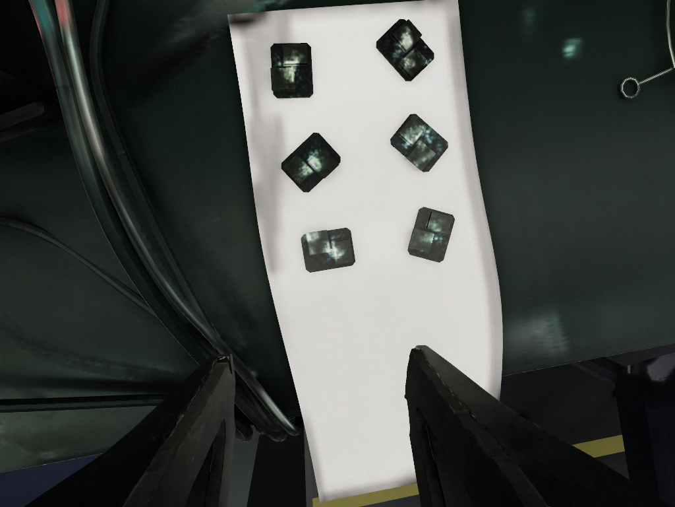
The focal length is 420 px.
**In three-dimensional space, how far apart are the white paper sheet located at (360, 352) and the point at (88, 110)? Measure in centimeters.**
12.7 centimeters

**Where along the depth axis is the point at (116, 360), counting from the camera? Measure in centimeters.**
17.1 centimeters

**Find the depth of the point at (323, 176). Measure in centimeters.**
16.6 centimeters

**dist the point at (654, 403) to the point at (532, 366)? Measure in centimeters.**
50.9 centimeters

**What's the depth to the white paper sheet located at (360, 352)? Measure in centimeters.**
17.6 centimeters

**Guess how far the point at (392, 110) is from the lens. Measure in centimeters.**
17.0 centimeters

